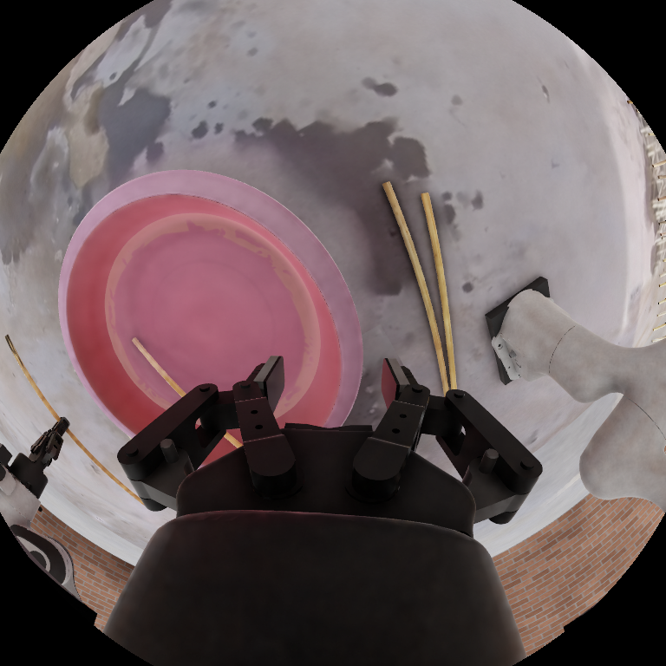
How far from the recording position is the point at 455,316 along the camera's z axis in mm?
455

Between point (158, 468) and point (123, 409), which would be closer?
point (158, 468)

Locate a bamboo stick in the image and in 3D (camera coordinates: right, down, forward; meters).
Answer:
[49,407], at (-0.533, 0.140, 0.265)

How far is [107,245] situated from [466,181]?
22.29 inches

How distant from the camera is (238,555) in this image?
2.0 centimetres

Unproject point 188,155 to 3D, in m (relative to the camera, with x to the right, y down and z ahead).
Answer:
(-0.227, -0.279, 0.299)

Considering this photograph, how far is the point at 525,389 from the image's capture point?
570 mm

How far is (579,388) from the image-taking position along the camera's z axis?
0.259 meters

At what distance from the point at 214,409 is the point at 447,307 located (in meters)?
0.424

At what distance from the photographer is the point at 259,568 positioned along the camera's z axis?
0.062 feet

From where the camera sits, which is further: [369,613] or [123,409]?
[123,409]

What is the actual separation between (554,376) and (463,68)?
564 mm

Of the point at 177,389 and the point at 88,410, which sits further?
the point at 88,410

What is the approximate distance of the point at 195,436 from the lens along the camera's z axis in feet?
0.288

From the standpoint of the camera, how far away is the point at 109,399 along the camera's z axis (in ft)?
1.125

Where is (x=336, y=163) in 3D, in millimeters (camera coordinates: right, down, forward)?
(6, -251, 330)

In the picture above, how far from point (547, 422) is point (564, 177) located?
30.92 inches

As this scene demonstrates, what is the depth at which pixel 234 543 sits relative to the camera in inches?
0.87
